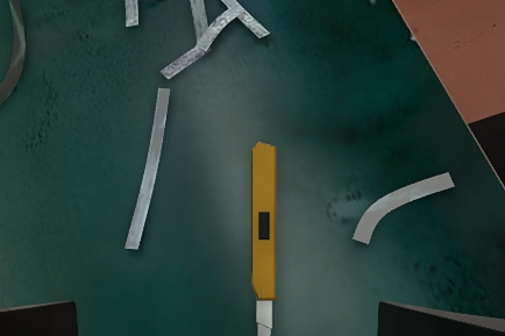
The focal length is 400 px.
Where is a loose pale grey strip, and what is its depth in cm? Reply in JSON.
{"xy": [140, 220], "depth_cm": 26.8}
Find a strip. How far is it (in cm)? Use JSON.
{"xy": [189, 55], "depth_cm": 31.3}
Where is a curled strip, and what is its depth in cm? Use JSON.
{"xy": [18, 16], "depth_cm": 32.2}
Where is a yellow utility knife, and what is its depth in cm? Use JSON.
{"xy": [262, 242], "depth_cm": 25.4}
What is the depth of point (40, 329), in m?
0.097
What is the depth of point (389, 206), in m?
0.270
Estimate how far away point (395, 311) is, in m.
0.100
